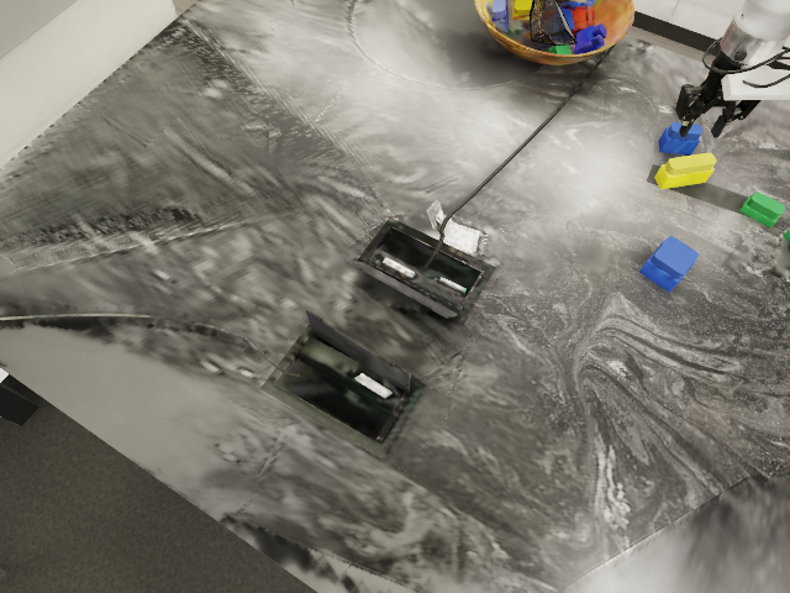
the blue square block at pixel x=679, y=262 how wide 82 millimeters.
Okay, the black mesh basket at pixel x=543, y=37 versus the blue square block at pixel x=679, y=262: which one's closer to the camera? The blue square block.
